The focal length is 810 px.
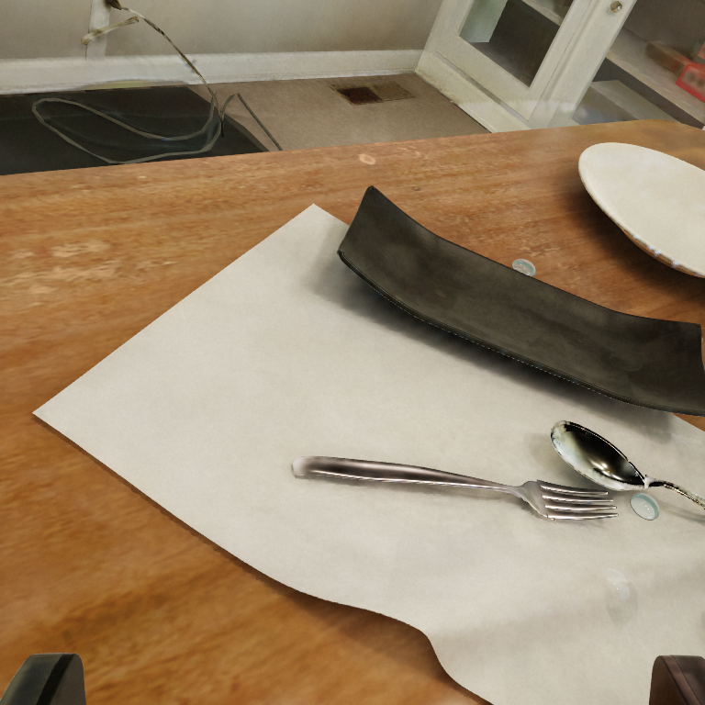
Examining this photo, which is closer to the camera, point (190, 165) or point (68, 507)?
point (68, 507)

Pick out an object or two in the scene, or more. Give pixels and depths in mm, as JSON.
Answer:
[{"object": "white plate", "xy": [645, 194], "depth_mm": 782}, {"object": "silver spoon", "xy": [599, 467], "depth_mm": 484}, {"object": "silver fork", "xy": [534, 497], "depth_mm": 448}, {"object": "black tray", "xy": [554, 322], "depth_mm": 568}, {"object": "glass pebble", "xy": [637, 502], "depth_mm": 466}]

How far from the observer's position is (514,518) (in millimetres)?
436

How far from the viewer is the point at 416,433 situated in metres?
0.459

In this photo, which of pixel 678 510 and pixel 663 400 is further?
pixel 663 400

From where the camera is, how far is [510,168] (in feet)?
2.454

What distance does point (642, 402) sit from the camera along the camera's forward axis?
0.509 m

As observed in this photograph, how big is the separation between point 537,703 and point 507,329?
0.252 meters

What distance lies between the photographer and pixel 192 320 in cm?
46.7

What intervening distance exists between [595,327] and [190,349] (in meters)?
0.291

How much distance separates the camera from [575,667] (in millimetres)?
381

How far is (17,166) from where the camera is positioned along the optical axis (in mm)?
1823

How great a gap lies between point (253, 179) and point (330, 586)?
33.6 centimetres

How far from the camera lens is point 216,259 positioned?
0.518m

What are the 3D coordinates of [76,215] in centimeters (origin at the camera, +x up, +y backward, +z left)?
(8.6, -50.6, 17.2)

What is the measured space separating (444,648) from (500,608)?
0.127 feet

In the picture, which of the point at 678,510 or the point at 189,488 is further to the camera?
the point at 678,510

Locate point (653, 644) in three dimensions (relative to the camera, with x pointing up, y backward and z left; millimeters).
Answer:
(-146, -405, -150)
